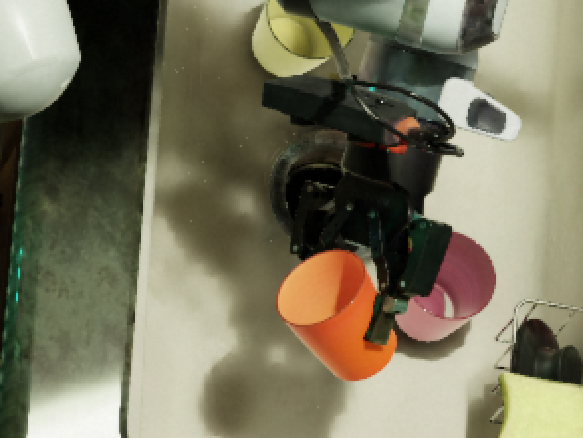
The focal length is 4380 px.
Prompt: distance camera the orange cup at (332, 308)
[cm] No need to be exact.
Response: Estimated at 342 centimetres.

Prompt: Estimate, in the real 3D scene, the distance from the orange cup at (332, 308) to the point at (137, 377). [cm] No need to be exact.
Response: They're about 18 centimetres apart.

Prompt: how far is it the point at (217, 179) to the point at (568, 421)
[cm] No need to be exact.
Response: Around 38 centimetres, point to point.

Prompt: Report the depth value at the point at (116, 137). [cm] No need to be exact.
Response: Its depth is about 334 centimetres.

Prompt: Please report the distance between the lens and the point at (137, 377). [cm] No need to be exact.
Response: I'd estimate 332 centimetres.

Prompt: What distance is the point at (449, 28) from the camera at, in cm? No need to be exact.
Response: Looks like 325 centimetres.

Prompt: Estimate the camera's range to the point at (568, 421). [cm] No need to be exact.
Response: Maybe 342 centimetres.

